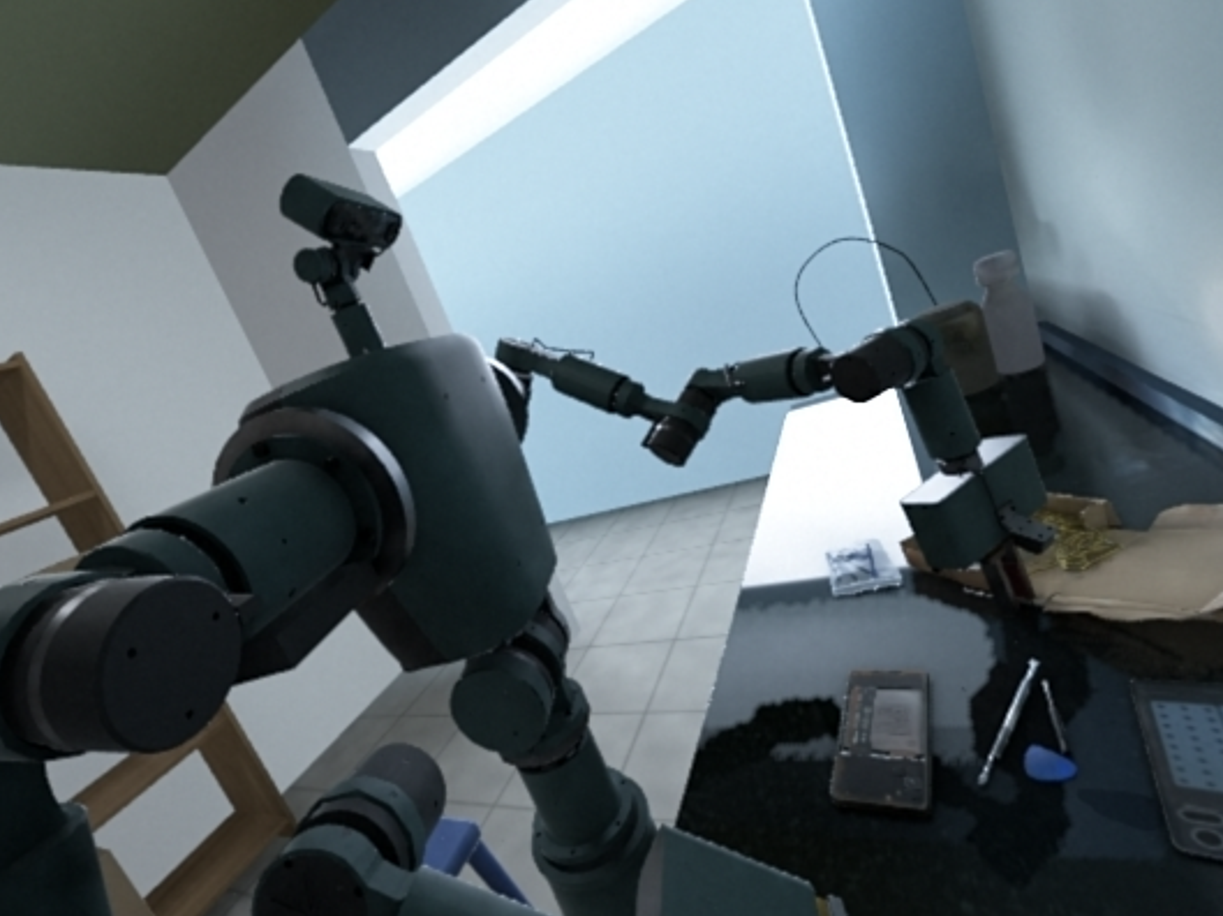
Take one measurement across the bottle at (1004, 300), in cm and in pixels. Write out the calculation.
Actual size ≈ 24.8 cm
Edges: (992, 254), (1024, 370)
Size in the image = √((1024 − 992)² + (370 − 254)²) = 120 px
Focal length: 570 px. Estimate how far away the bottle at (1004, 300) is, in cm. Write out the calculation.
Depth = focal length × actual size ÷ size in the image = 570 × 24.8 ÷ 120 = 117.8 cm
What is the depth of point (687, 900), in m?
0.25
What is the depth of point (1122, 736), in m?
0.43
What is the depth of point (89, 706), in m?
0.22
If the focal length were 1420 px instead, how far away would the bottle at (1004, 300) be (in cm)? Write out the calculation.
Depth = focal length × actual size ÷ size in the image = 1420 × 24.8 ÷ 120 = 293.5 cm
